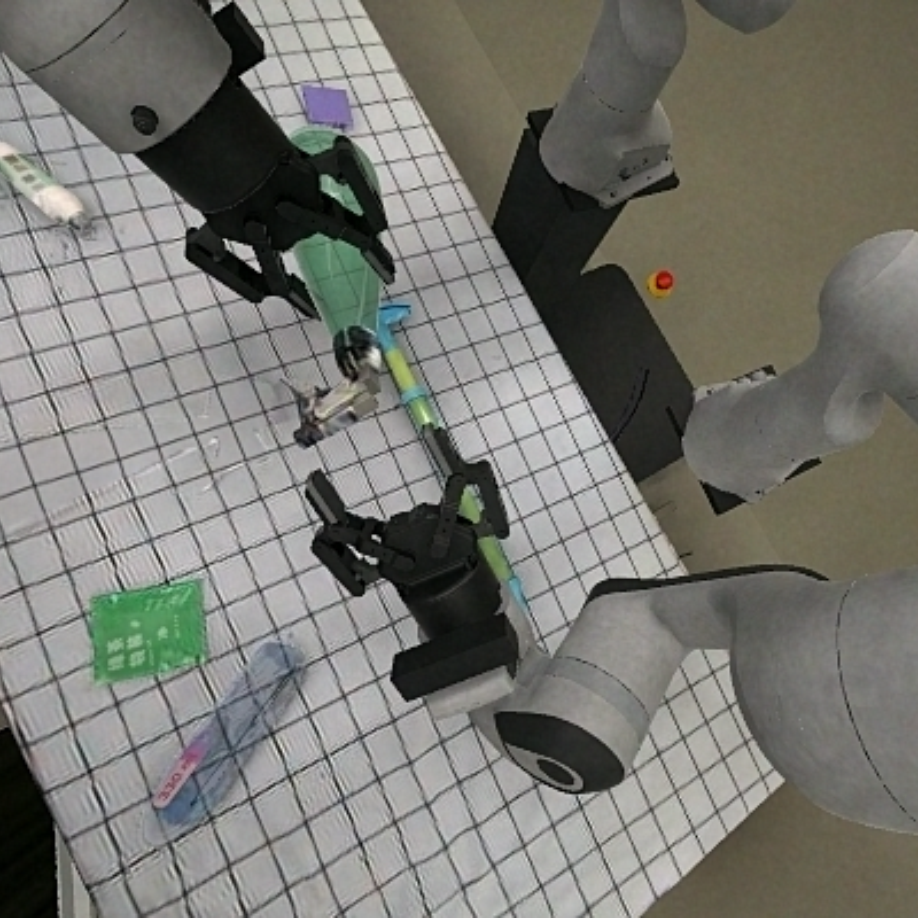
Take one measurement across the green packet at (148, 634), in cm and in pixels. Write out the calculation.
Real span: about 8.7 cm
Edge pixels: (142, 589), (155, 674)
Span in pixels = sqrt((155 - 142)^2 + (674 - 589)^2) = 86 px
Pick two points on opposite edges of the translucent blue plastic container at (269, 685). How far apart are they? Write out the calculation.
Real span: about 5.6 cm
Edge pixels: (199, 727), (245, 759)
Span in pixels = sqrt((245 - 199)^2 + (759 - 727)^2) = 56 px
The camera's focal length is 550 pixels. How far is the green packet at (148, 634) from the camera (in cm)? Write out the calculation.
Distance from the camera = focal length * real span / span in pixels = 550 * 8.7 / 86 = 55.6 cm
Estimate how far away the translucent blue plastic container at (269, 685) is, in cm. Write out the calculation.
Distance from the camera = focal length * real span / span in pixels = 550 * 5.6 / 56 = 55.0 cm
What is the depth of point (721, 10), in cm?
56.4
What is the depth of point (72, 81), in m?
0.26
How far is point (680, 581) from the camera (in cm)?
44.3
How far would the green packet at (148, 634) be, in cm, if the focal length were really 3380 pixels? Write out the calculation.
Distance from the camera = focal length * real span / span in pixels = 3380 * 8.7 / 86 = 341.9 cm
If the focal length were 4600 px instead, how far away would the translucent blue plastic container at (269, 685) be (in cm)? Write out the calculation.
Distance from the camera = focal length * real span / span in pixels = 4600 * 5.6 / 56 = 460.0 cm
